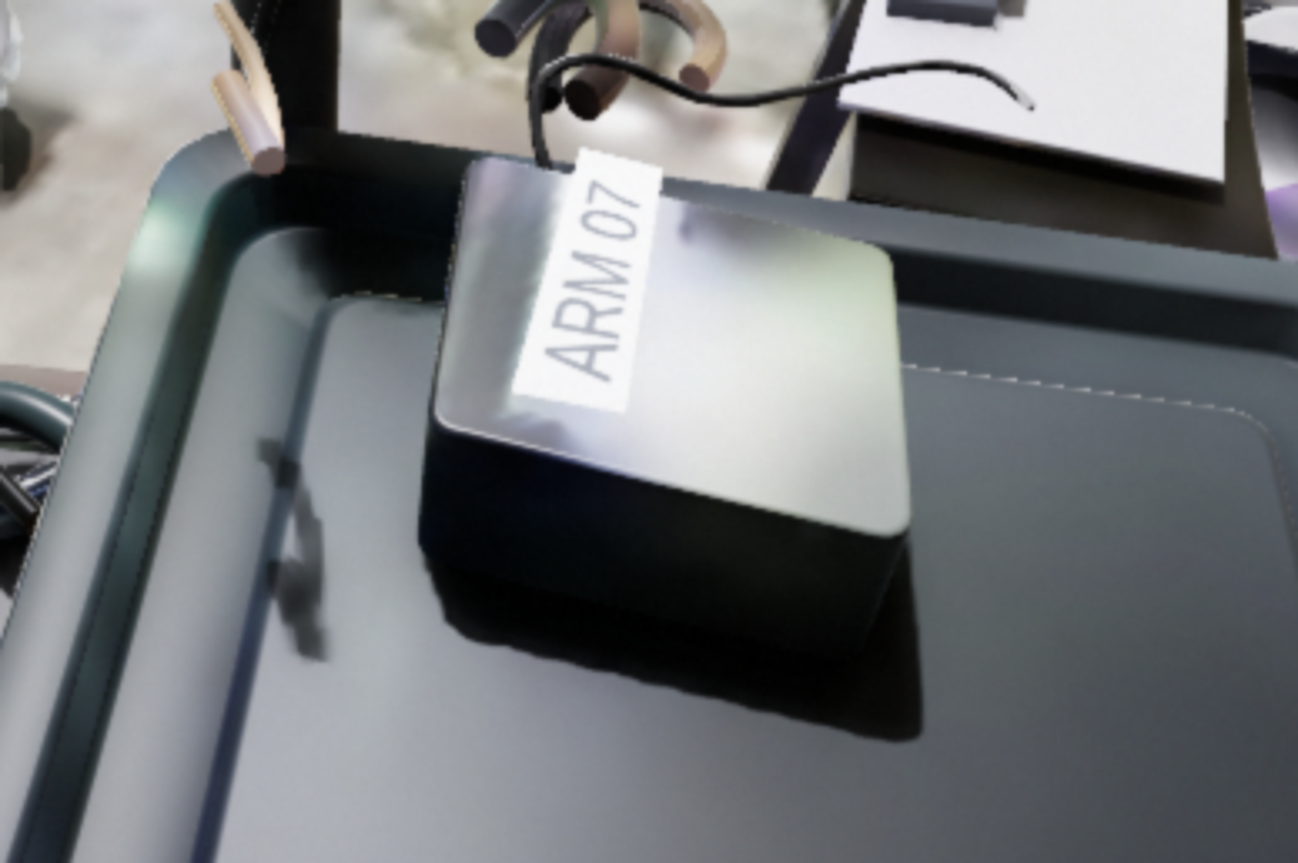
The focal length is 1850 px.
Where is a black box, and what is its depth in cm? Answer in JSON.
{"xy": [717, 362], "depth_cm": 46.1}
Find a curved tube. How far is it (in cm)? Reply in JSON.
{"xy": [704, 71], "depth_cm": 71.7}
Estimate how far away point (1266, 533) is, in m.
0.515
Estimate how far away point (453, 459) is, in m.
0.442
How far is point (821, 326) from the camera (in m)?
0.474
